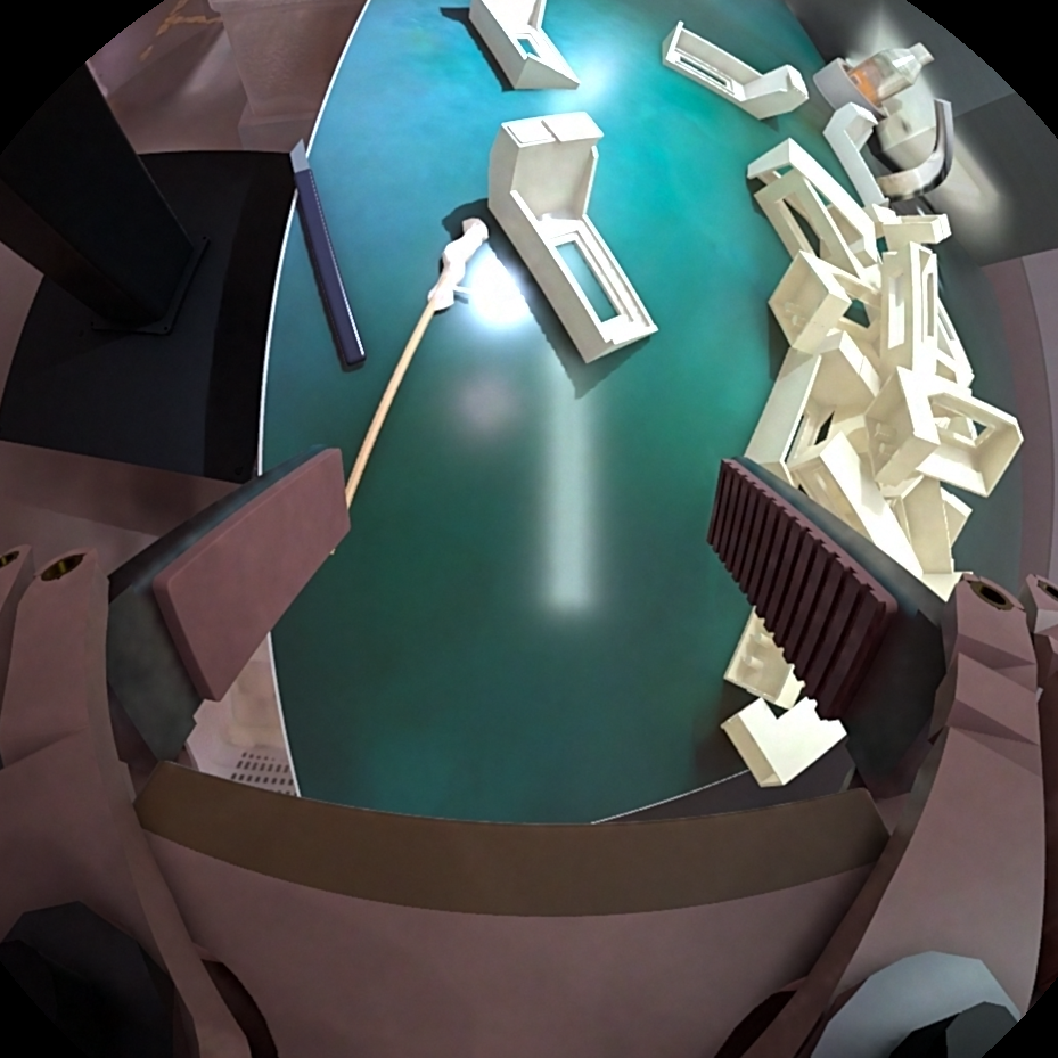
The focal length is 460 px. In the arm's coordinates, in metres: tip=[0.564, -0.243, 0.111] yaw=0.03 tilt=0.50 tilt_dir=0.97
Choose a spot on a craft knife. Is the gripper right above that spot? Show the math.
Craft knife: pixel (303, 178)
Spot straight below the gripper: (461, 491)
Gap right in the image ≈ -0.094 m
Gap up in the image ≈ 0.162 m
Image right, in the arm's axes = (cos(yaw), sin(yaw)) = (cos(0.03), sin(0.03)) = (1.000, 0.030)
Image up, in the arm's axes = (-sin(yaw), cos(yaw)) = (-0.030, 1.000)
Move = gap right × image right + gap up × image up = -0.094 × (1.000, 0.030) + 0.162 × (-0.030, 1.000) = (-0.099, 0.159) m
New position = tip + move = (0.564, -0.243) + (-0.099, 0.159) = (0.465, -0.084) m
Distance to move = √((-0.099)² + 0.159²) = 0.187 m
Lined up (within 0.02 m)? 0.187 ≥ 0.02, so no
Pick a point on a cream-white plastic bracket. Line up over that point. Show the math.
Cream-white plastic bracket: pixel (913, 428)
Spot straight below the gripper: (461, 491)
Gap right in the image ≈ 0.200 m
Gap up in the image ≈ 0.043 m
Image right, in the arm's axes = (cos(yaw), sin(yaw)) = (cos(0.03), sin(0.03)) = (1.000, 0.030)
Image up, in the arm's axes = (-sin(yaw), cos(yaw)) = (-0.030, 1.000)
Move = gap right × image right + gap up × image up = 0.200 × (1.000, 0.030) + 0.043 × (-0.030, 1.000) = (0.199, 0.049) m
New position = tip + move = (0.564, -0.243) + (0.199, 0.049) = (0.763, -0.194) m
Distance to move = √(0.199² + 0.049²) = 0.205 m
Already lined up (within 0.02 m)? 0.205 ≥ 0.02, so no
